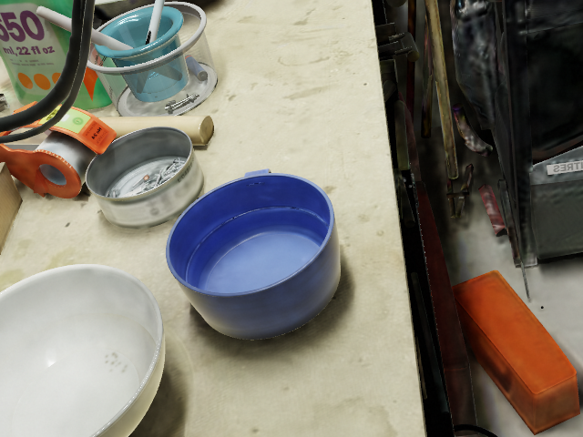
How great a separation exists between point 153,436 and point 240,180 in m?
0.17

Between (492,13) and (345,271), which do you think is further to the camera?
(492,13)

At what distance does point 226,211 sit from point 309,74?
21.1cm

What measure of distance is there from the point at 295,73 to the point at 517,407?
952mm

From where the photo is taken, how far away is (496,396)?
143.5 centimetres

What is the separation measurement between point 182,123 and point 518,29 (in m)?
0.81

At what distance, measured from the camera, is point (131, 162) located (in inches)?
24.49

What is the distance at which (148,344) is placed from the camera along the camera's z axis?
1.516 feet

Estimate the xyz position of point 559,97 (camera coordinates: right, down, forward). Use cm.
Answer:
(50.1, -22.5, 140.5)

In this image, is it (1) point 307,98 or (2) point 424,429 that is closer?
(2) point 424,429

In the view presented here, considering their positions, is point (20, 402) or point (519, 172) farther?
point (519, 172)

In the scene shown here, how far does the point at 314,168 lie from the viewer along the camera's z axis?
57.2 cm

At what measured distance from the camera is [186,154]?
0.61m

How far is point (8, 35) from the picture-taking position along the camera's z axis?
2.242ft

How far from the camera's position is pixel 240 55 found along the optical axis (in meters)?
0.73

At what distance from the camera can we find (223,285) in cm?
49.9

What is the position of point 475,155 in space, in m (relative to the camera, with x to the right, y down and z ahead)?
(0.473, -0.163, 1.940)

